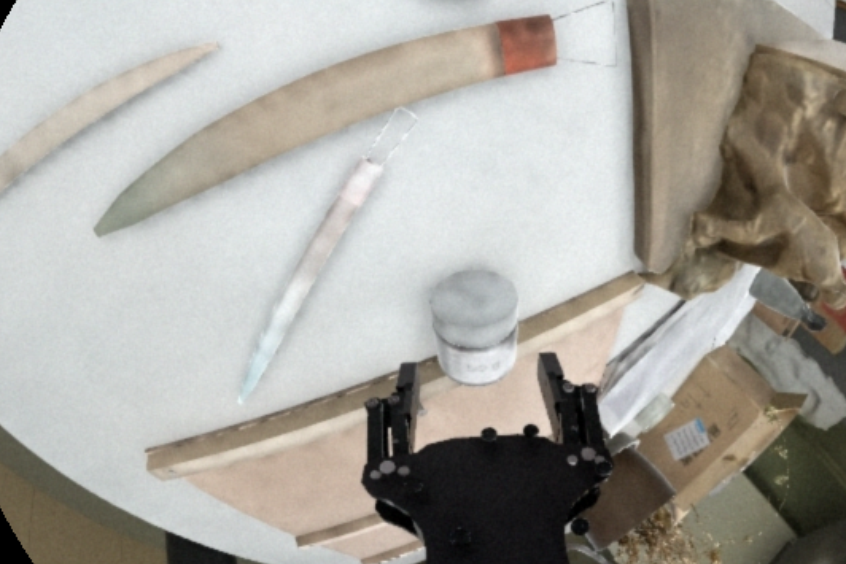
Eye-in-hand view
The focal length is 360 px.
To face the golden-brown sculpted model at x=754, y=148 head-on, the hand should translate 22.5 cm to the right and 11.8 cm up.
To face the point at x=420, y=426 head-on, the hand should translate 4.4 cm to the left and 13.1 cm down.
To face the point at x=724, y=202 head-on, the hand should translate 20.8 cm to the right and 6.9 cm up.
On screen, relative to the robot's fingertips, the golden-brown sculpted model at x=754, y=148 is higher.
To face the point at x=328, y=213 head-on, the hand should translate 6.9 cm to the left and 7.9 cm up.
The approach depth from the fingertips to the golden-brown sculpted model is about 8.5 cm.
